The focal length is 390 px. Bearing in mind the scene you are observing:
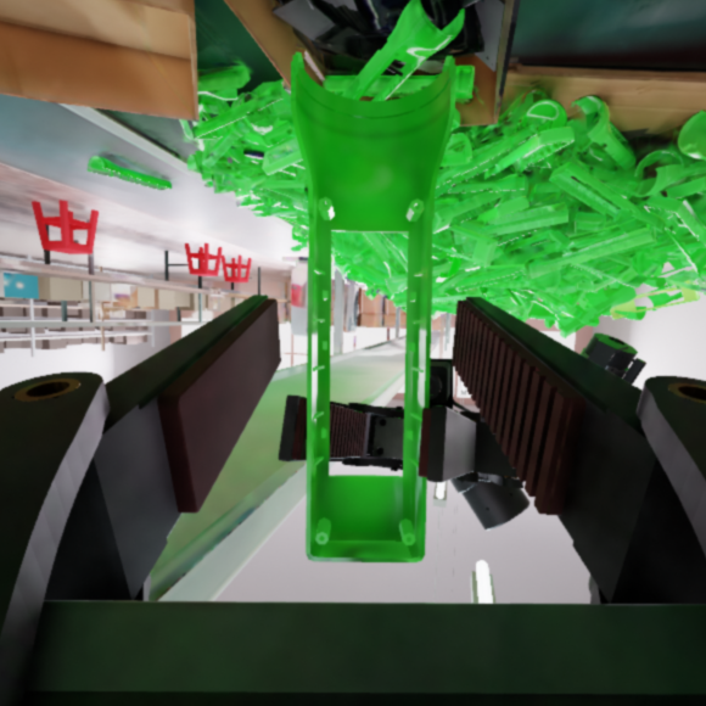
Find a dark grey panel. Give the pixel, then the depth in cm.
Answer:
[308, 22], 36.4 cm

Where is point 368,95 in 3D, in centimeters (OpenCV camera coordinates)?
(1.9, -31.3, 47.6)

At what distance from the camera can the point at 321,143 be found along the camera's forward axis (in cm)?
14.2

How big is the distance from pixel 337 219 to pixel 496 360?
0.08 meters

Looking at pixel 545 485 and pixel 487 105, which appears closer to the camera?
pixel 545 485

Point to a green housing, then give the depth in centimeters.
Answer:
[381, 146], 15.0 centimeters

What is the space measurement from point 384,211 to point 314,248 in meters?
0.03

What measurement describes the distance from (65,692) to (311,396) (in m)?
0.11

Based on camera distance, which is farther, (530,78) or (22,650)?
(530,78)

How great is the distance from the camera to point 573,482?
58mm

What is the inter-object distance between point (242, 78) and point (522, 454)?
1.898ft

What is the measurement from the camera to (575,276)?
73.2 centimetres

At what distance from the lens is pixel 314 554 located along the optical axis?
13.6 centimetres

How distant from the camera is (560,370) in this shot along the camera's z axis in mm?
64

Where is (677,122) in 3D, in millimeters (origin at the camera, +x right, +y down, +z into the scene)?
(422, -300, 498)

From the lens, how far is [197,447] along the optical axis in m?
0.06

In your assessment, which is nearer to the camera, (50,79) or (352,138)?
(352,138)

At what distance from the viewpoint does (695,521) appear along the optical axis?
3.0 centimetres

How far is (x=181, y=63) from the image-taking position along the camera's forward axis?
47.6cm
